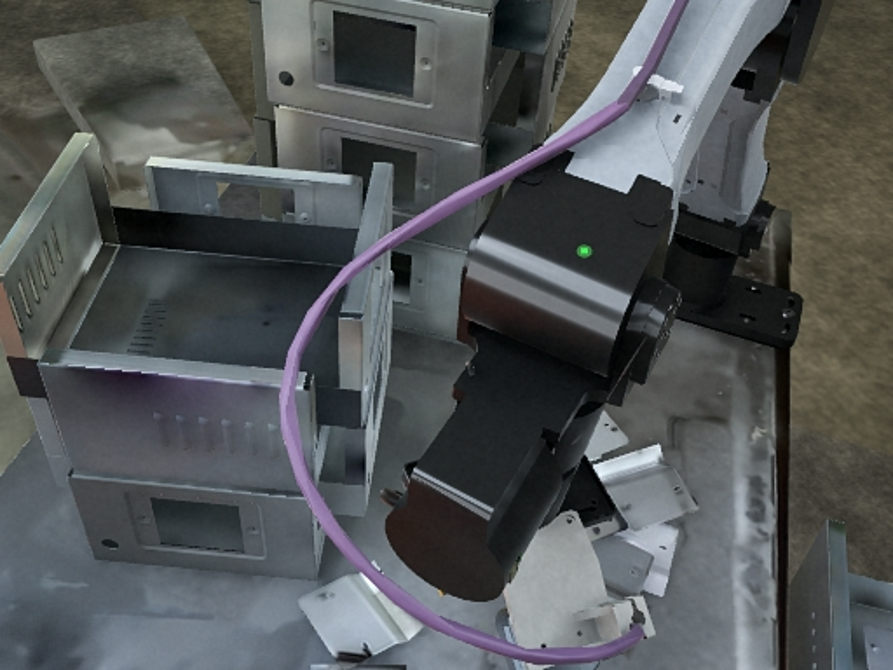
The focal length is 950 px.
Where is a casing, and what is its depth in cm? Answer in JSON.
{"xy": [170, 522], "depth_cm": 67.6}
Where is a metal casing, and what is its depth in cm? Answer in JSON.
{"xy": [182, 410], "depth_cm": 54.3}
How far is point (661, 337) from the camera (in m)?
0.383
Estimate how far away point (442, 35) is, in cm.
60.3
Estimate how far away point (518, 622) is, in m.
0.466
